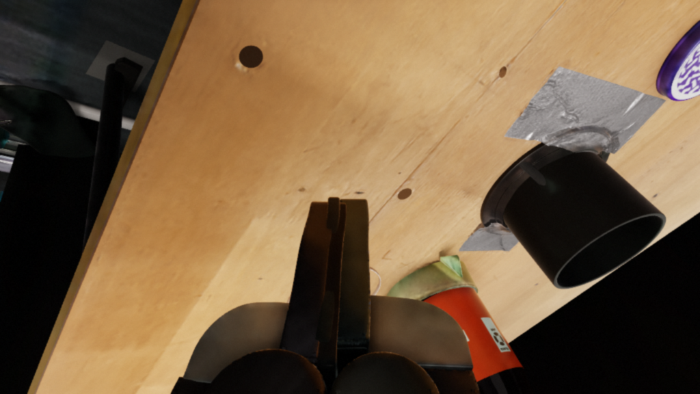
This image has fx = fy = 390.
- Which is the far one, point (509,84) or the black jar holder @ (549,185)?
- the black jar holder @ (549,185)
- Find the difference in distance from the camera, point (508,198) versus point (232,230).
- 6.0 cm
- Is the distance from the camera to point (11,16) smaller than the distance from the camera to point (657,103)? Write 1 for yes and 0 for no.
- 0
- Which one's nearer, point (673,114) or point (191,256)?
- point (191,256)
